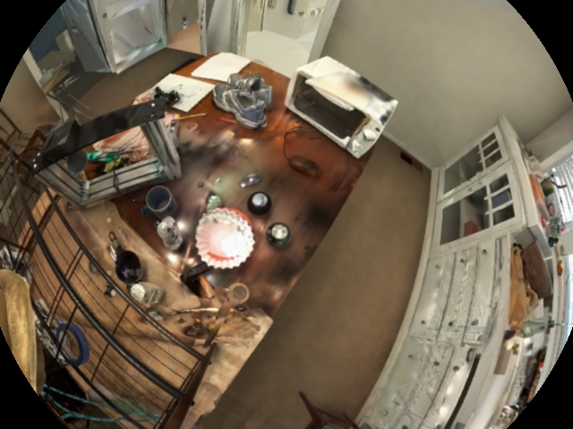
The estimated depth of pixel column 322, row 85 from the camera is 56.3cm.
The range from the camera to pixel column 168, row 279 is 49.2cm.
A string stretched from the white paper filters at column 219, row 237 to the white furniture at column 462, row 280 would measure 144.2cm.
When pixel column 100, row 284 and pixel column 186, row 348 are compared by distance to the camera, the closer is pixel column 186, row 348.
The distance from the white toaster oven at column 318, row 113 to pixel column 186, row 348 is 78.3cm.
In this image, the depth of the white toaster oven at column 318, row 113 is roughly 69.1cm.
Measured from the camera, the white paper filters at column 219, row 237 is 54.2cm away.
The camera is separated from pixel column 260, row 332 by 48.9cm.
